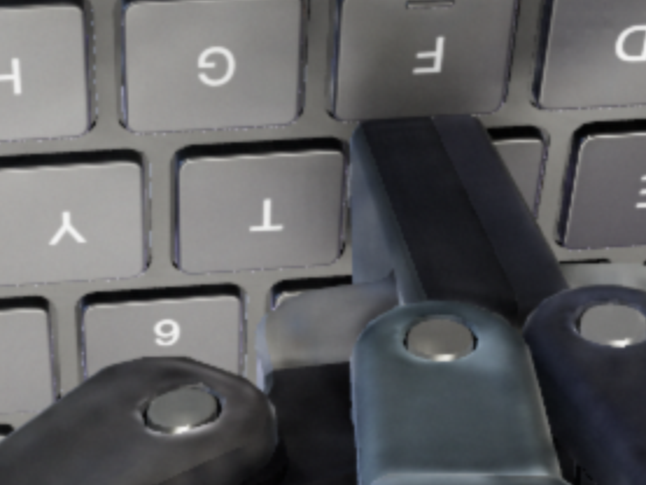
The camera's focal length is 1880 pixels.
- Distance between the surface at column 164, row 343 and the surface at column 565, row 315 please
In centimetres, please.
- Straight line: 7 cm.
- Is the surface at column 390, row 166 set back farther from the camera than the surface at column 329, row 381?
- Yes
- Need depth of the surface at column 164, row 343 from the camera. In centimetres, please.
- The depth is 19 cm.
- For this image, determine the depth of the surface at column 565, row 315. In centimetres, please.
- It's 13 cm away.
- I need the actual distance from the surface at column 469, row 159 to the surface at column 329, row 381, not the on-screen one. In centimetres, please.
- About 3 cm apart.
- In this image, is the surface at column 469, row 159 over 8 cm away from the camera?
- Yes
- From where this photo was taken, how far away is the surface at column 411, row 33 in centimetres?
- Its depth is about 17 cm.
